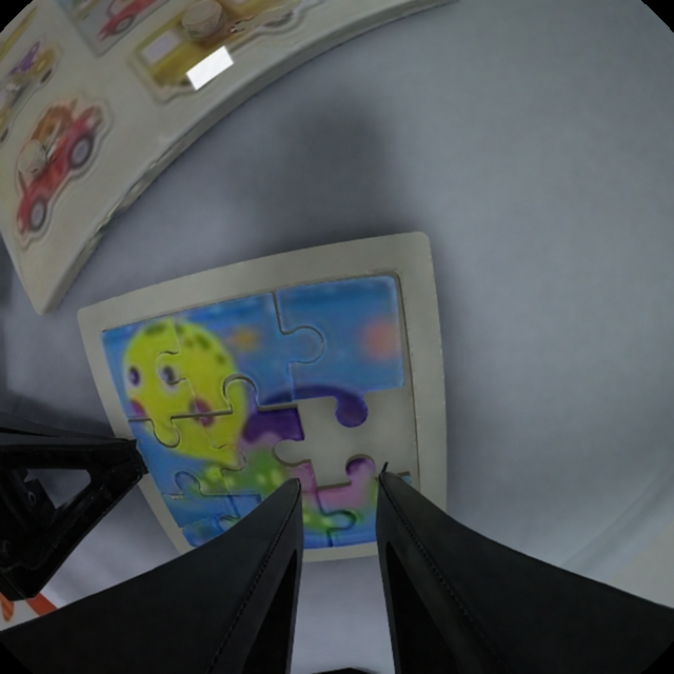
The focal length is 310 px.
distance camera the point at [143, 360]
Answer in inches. About 3.1 inches
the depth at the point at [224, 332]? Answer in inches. About 3.1 inches
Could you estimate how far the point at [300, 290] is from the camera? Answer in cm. About 7.6 centimeters
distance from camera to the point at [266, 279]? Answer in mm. About 75 millimeters
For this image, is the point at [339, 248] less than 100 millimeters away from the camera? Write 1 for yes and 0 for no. 1
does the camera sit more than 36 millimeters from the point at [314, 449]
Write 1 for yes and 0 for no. 1
